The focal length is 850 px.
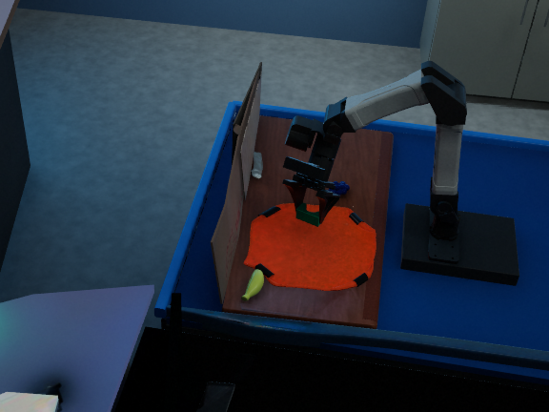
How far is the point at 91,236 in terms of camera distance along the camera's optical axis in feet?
10.226

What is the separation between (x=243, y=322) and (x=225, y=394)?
0.607 ft

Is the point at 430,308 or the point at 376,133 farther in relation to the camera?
the point at 376,133

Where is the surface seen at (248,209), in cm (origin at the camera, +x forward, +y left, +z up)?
(213.9, 6.6, -0.8)

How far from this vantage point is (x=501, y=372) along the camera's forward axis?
71.62 inches

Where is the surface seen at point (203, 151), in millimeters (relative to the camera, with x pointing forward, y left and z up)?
(3562, 298, 230)

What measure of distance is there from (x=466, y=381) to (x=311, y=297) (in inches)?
14.83

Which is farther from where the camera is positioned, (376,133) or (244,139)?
(376,133)

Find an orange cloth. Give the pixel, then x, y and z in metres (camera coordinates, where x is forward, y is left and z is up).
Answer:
(341, 246), at (2.049, -0.161, -0.097)

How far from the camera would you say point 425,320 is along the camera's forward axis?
6.289 feet

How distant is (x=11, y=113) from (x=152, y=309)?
910 millimetres

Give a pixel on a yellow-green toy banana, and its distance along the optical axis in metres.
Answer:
(254, 281), 1.899 metres

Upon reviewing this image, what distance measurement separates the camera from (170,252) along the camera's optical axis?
307.9 centimetres

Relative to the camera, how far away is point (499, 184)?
7.602 feet

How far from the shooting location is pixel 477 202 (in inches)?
88.65

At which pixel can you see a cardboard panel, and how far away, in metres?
(229, 225), 1.926 metres

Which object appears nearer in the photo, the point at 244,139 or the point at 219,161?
the point at 244,139

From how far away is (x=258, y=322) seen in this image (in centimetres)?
184.9

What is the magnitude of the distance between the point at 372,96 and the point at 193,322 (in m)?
0.630

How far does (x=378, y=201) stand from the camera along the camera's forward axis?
7.190 ft

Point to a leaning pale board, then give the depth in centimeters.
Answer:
(253,128), 226.4 centimeters
